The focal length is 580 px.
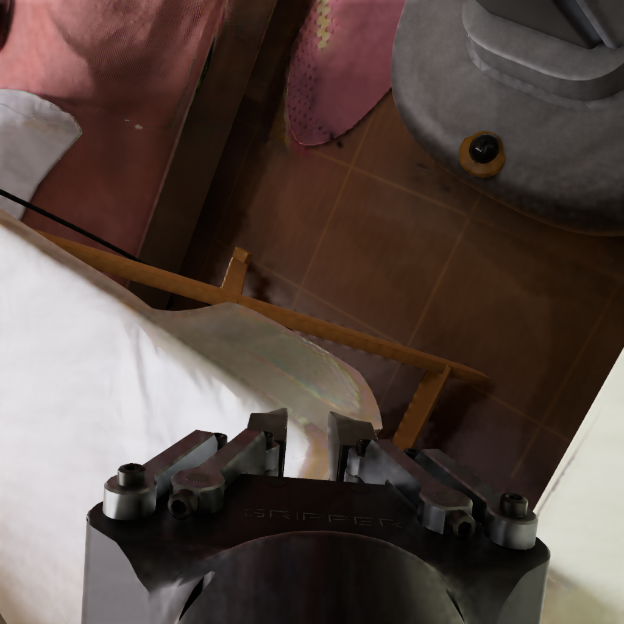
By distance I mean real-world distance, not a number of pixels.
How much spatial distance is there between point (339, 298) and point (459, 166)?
46.5 centimetres

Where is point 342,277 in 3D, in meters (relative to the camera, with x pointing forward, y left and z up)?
(1.269, -0.066, 0.075)

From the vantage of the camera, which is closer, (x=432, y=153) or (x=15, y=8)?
(x=432, y=153)

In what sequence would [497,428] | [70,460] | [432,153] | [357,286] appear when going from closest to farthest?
[70,460] < [432,153] < [497,428] < [357,286]

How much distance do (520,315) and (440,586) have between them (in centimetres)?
104.7

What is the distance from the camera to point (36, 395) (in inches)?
21.26

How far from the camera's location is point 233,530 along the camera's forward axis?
0.112 meters

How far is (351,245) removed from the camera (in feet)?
4.127

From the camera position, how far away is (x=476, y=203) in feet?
3.658

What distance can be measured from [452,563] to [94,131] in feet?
3.562

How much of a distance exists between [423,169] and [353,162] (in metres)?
0.162

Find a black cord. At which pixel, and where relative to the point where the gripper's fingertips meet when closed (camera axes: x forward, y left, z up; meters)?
(48, 214), offset (0.581, 0.367, 0.179)

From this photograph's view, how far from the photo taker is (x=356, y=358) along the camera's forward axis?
1249mm

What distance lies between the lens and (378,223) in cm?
122.5

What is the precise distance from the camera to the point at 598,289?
1003 mm

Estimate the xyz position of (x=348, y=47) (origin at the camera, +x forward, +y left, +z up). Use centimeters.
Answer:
(125.8, -8.0, 57.2)

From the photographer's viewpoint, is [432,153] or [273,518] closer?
[273,518]

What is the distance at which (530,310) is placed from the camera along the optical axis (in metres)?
1.061
